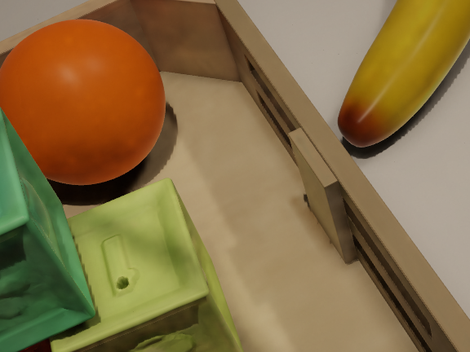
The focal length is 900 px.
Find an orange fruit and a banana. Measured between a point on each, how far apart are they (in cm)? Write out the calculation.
Orange fruit: pixel (98, 77), depth ~ 35.3 cm
Banana: pixel (412, 34), depth ~ 37.1 cm
Difference in the image plane ~ 12.7 cm
Depth difference = 37.1 - 35.3 = 1.8 cm
Straight-line distance = sqrt(difference in the image plane**2 + depth difference**2) = sqrt(12.7**2 + 1.8**2) = 12.8 cm
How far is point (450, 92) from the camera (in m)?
0.391
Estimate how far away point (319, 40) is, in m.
0.431
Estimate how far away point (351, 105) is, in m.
0.367
